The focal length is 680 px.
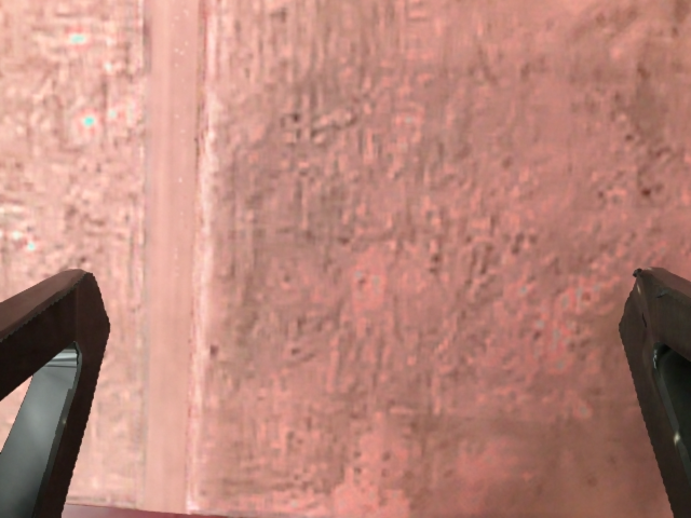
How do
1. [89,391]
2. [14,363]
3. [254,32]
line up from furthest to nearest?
[254,32] → [89,391] → [14,363]

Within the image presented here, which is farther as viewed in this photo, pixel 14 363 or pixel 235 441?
pixel 235 441

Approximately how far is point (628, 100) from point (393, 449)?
0.095m

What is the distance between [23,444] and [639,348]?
9.8 cm

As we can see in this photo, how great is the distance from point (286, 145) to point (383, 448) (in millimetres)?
73

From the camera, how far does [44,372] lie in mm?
107

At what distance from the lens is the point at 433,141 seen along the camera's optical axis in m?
0.148

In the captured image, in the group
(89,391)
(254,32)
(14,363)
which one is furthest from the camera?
(254,32)

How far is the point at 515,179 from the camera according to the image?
0.492 feet

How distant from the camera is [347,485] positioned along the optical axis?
160mm

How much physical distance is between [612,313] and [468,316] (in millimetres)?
33

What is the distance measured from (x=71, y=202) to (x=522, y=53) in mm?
103

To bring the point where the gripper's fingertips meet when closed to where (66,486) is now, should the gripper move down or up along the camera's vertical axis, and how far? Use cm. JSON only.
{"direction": "down", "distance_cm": 2.9}

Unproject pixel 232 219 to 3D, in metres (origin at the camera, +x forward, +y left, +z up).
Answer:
(0.150, 0.025, 0.009)

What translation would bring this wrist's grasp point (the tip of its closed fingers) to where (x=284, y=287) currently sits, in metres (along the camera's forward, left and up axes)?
(0.035, 0.017, 0.000)

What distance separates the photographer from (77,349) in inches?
4.21

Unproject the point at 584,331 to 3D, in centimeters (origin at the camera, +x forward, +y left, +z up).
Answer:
(15.5, -5.5, -1.7)

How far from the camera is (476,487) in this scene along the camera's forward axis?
0.160 m

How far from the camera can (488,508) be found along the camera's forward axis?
161 mm

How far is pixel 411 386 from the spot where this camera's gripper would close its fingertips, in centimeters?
4.7

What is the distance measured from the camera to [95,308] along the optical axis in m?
0.114

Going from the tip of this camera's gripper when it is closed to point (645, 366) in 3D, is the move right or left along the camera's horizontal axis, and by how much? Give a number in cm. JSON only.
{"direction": "right", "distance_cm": 4.5}

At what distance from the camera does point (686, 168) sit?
0.150m

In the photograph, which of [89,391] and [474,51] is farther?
[474,51]

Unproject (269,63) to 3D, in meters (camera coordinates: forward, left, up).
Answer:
(0.145, 0.016, 0.042)

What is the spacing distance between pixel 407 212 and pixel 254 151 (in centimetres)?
3.6

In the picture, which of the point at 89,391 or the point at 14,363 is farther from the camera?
the point at 89,391
